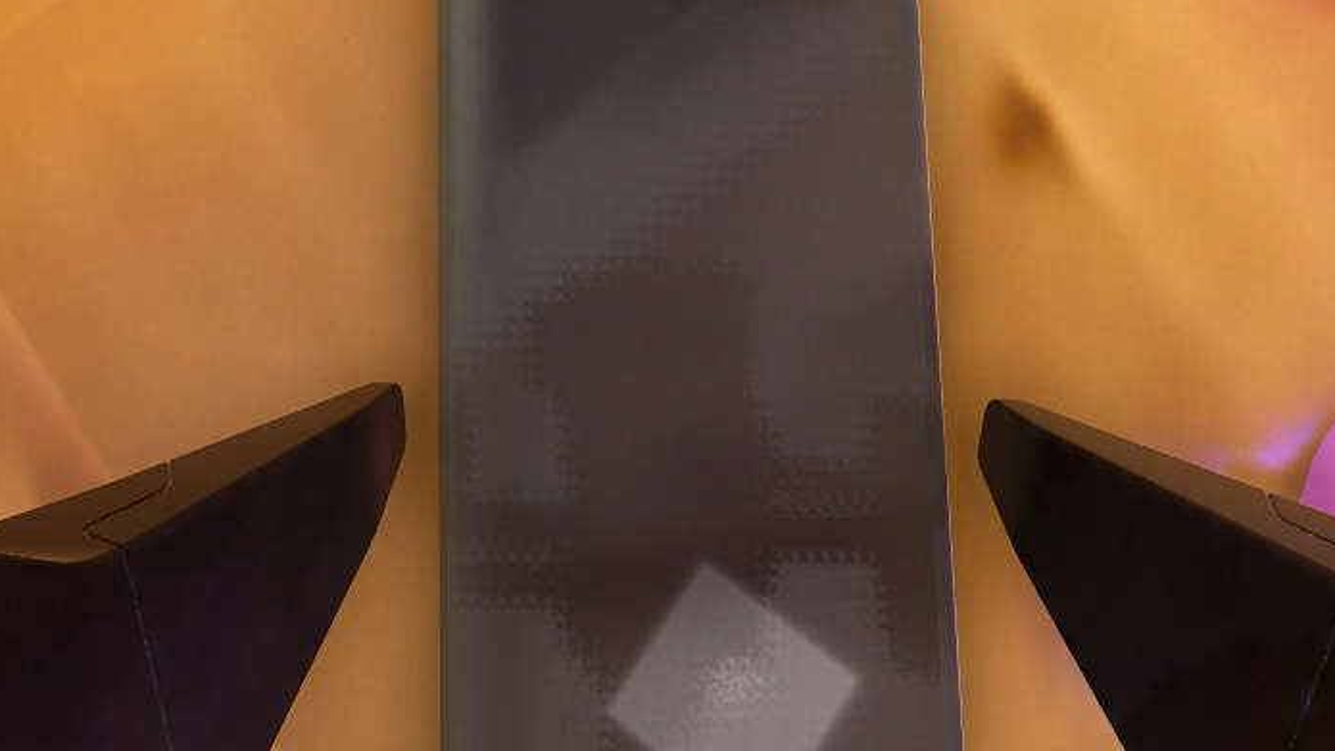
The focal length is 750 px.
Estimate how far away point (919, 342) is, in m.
0.110
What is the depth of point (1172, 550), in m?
0.073
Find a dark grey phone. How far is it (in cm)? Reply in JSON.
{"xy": [592, 588], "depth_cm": 10.8}
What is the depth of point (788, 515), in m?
0.108
